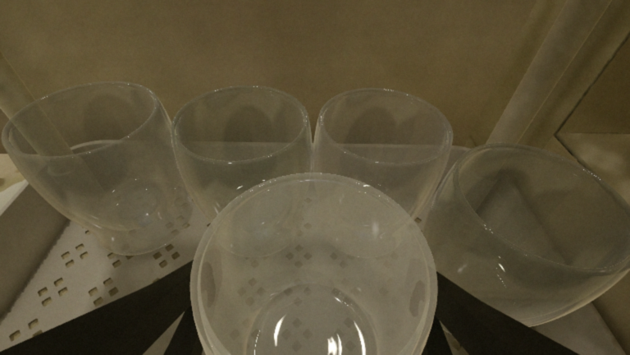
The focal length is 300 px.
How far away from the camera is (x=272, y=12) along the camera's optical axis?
179mm

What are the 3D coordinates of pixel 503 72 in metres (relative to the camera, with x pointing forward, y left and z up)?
(0.206, -0.129, 0.072)

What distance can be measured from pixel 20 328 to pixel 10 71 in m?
0.130

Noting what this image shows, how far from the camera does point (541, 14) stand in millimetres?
173

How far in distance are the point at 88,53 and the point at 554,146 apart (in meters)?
0.284

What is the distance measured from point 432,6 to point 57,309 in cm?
27.2

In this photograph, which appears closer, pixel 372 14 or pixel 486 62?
pixel 372 14

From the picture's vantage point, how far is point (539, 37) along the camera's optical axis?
17.4 centimetres

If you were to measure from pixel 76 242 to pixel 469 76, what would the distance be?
28.4 centimetres

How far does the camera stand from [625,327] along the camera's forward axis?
126 mm

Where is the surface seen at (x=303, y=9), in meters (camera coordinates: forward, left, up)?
(0.178, 0.007, 0.099)

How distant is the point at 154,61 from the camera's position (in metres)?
0.198

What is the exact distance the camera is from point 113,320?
61 mm

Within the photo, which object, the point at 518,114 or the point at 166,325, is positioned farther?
the point at 518,114

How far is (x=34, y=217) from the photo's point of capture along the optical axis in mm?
181

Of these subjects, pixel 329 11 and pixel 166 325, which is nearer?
pixel 166 325

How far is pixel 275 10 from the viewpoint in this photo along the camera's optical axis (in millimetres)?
178
